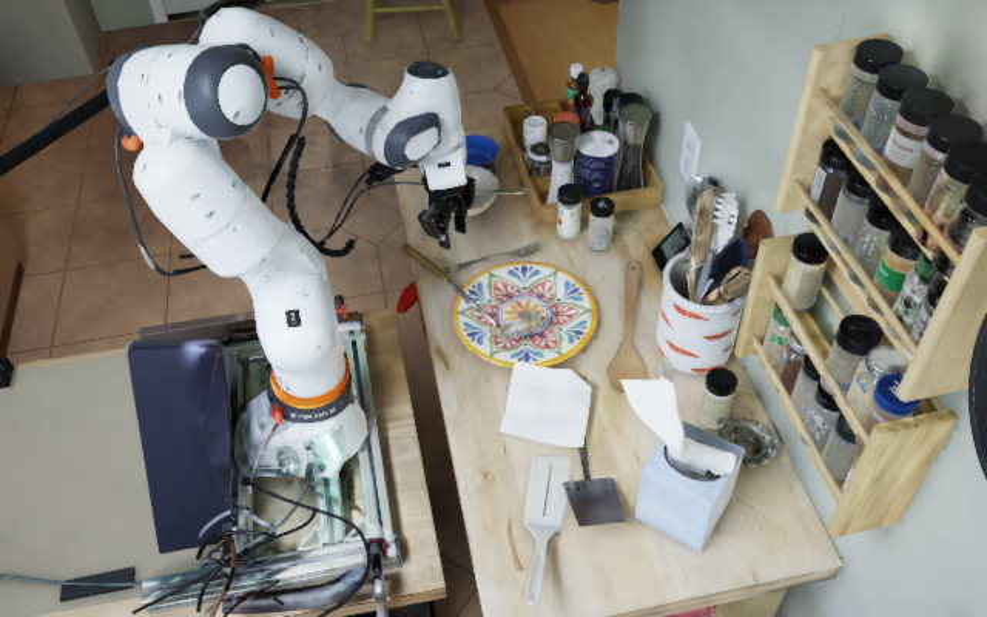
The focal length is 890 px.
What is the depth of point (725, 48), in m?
1.429
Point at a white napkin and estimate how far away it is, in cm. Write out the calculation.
Location: (543, 398)
Edge pixels: (507, 398), (588, 411)
Span in pixels = √((588 - 507)² + (411 - 398)²) = 82 px
True span ≈ 14.3 cm
Depth = focal length · true span / span in pixels = 890 · 14.3 / 82 = 155.2 cm
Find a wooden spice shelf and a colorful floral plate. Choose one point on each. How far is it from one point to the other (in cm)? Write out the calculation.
Wooden spice shelf: pixel (811, 125), depth ≈ 103.7 cm
Colorful floral plate: pixel (559, 309), depth ≈ 167.3 cm
Gap across the image ≈ 32.8 cm
Depth gap = 167.3 - 103.7 = 63.6 cm
Distance = √(gap across the image² + depth gap²) = √(32.8² + 63.6²) = 71.6 cm
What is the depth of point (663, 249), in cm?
173.3
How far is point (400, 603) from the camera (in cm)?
139.0
